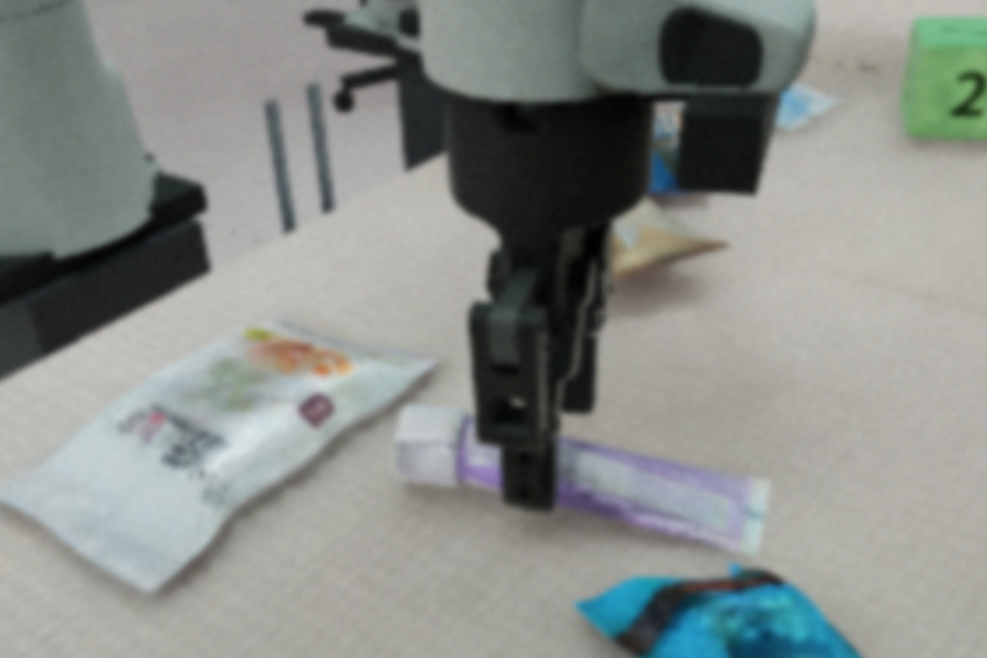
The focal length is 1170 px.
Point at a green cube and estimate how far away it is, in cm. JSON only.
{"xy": [957, 89], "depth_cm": 80.4}
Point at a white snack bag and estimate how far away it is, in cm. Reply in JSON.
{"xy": [194, 418], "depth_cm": 53.9}
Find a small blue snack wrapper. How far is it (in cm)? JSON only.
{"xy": [673, 610], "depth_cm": 42.3}
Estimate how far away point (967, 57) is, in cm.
79.1
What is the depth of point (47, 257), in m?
0.73
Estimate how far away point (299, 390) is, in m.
0.56
